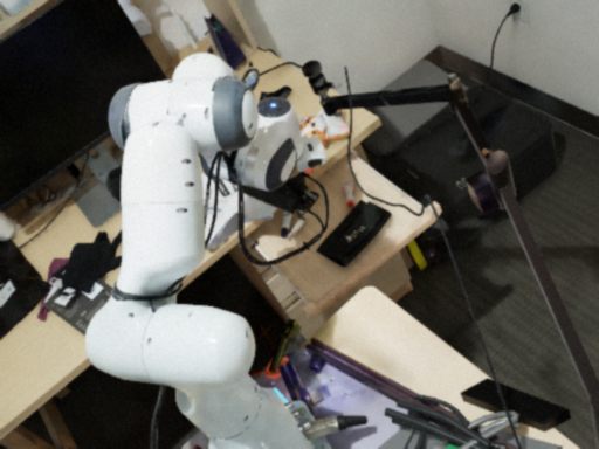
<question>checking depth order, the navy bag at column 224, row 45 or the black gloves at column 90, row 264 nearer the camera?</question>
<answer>The black gloves.</answer>
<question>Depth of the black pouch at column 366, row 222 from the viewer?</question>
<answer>1.69 meters.</answer>
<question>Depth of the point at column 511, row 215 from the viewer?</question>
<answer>1.13 meters.</answer>
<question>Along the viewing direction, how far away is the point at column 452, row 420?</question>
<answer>1.14 meters.</answer>
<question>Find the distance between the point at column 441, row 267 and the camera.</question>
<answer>2.40 meters.</answer>
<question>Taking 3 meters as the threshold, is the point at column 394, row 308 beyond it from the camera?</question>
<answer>No.</answer>
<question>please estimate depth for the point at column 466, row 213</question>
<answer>2.32 meters.</answer>
